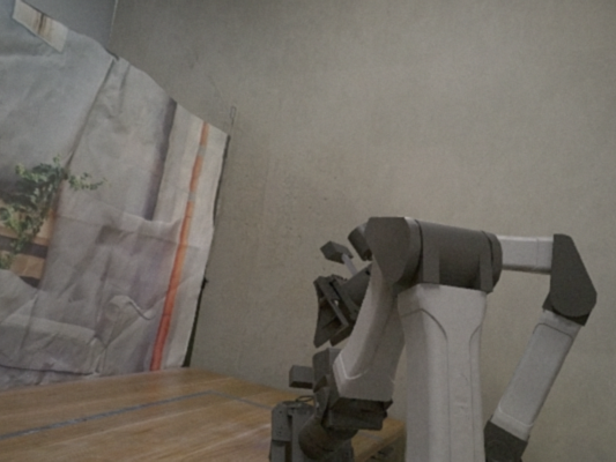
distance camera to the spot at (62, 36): 1.18 metres
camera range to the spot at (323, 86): 1.68 metres
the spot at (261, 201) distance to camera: 1.71 metres
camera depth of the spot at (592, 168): 1.28 metres
